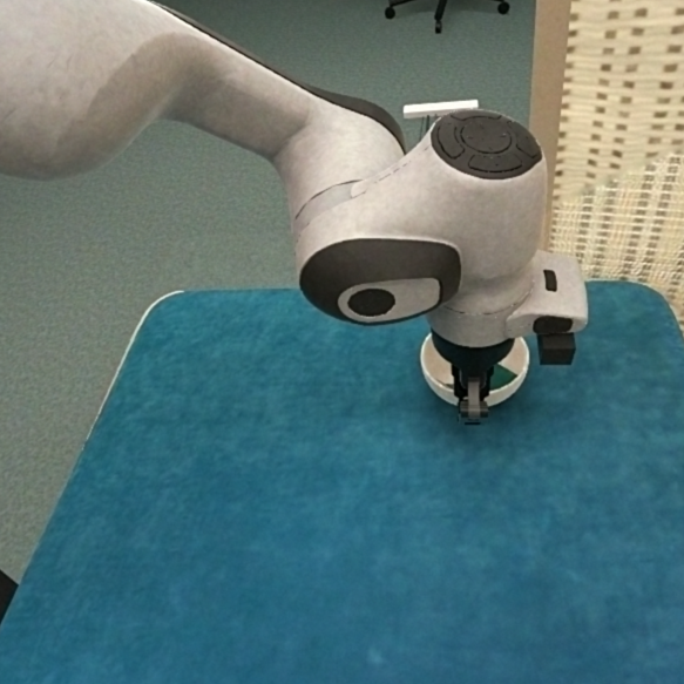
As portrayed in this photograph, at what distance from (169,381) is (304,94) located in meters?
0.485

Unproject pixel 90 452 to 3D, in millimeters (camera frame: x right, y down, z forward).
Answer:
(-299, 131, 778)

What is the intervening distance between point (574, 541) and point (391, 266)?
0.366m

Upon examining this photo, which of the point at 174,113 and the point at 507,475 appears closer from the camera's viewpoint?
the point at 174,113

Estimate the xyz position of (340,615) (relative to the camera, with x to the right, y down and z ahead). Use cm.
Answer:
(-0.1, 25.3, 60.0)

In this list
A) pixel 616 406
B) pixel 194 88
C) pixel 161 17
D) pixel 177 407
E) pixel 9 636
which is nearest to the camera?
pixel 161 17

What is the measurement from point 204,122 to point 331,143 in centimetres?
8.9

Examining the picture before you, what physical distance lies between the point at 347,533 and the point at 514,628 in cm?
18.0

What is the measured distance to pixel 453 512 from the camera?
0.654 metres

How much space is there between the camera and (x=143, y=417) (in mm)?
804

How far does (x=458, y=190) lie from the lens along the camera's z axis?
389mm

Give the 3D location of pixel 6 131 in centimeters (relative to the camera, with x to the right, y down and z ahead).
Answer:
(-15.2, -9.5, 29.5)

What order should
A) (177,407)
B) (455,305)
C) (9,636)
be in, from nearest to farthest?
(455,305) → (9,636) → (177,407)

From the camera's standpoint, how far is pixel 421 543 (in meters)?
0.636

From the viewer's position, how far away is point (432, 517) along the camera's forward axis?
653 millimetres

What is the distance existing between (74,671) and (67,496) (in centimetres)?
19.8

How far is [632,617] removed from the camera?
56.0 centimetres

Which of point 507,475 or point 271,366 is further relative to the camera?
point 271,366

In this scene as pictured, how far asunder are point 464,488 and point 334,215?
0.367 m

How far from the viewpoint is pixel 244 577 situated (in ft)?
2.099

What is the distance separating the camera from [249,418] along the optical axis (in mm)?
778

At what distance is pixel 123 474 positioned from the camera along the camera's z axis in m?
0.748

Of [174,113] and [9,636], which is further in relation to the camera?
[9,636]
